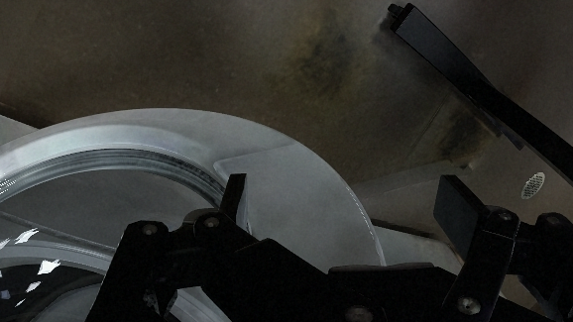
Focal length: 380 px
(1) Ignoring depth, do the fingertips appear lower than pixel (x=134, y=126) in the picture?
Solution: Yes.
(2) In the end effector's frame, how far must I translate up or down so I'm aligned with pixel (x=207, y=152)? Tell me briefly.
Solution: Move the gripper 3.9 cm down.
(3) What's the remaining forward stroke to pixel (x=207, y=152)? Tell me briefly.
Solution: Close to 14.2 cm.
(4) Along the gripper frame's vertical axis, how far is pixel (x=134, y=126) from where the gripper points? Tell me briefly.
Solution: It's 3.3 cm down.
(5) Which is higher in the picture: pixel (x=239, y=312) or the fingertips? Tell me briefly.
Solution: The fingertips are higher in the picture.
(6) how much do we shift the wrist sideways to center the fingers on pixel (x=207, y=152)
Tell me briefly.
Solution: Probably 9.0 cm left.
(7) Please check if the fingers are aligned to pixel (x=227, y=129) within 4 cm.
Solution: No.
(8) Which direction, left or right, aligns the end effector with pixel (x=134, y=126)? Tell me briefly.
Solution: Confirmed: left.
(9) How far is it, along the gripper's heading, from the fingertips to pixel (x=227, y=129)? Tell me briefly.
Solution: About 15.8 cm along the axis.
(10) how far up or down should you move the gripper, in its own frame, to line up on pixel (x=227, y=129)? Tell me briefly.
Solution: Move 2.4 cm down.
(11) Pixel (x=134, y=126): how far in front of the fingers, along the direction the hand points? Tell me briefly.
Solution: Roughly 19.4 cm ahead of the tips.
